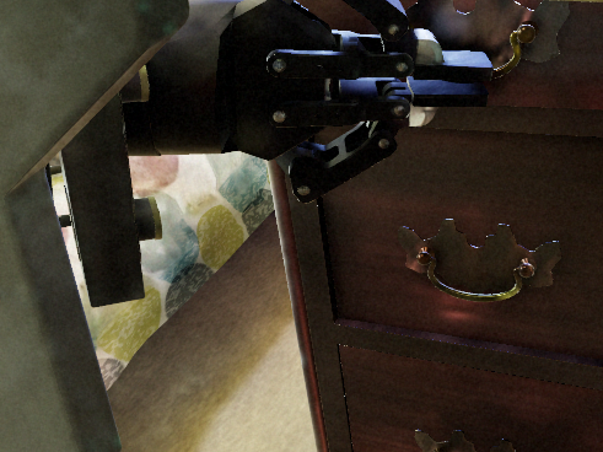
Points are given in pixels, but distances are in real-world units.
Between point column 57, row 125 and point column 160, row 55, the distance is 197 mm.
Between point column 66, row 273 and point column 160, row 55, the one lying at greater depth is point column 160, row 55.
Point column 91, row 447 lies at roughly 174 mm from the camera.
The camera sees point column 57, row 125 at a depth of 128 mm.
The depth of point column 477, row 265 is 444 mm.
